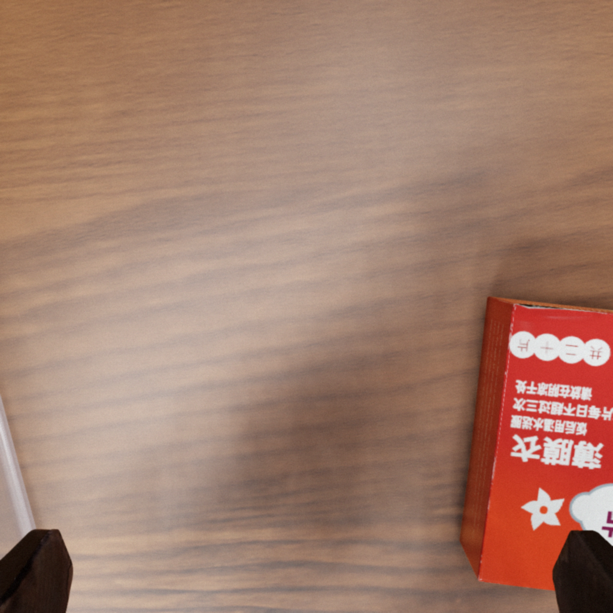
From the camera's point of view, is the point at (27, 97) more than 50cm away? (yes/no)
no

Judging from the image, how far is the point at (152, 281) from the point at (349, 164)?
The estimated distance from the point at (349, 164) to the point at (152, 281) is 7.9cm.

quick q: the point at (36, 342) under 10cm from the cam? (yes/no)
no

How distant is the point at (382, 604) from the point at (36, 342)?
The point at (36, 342) and the point at (382, 604) are 15.6cm apart.

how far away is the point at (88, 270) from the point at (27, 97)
The actual distance between the point at (27, 97) and the point at (88, 270) is close to 6.2cm.

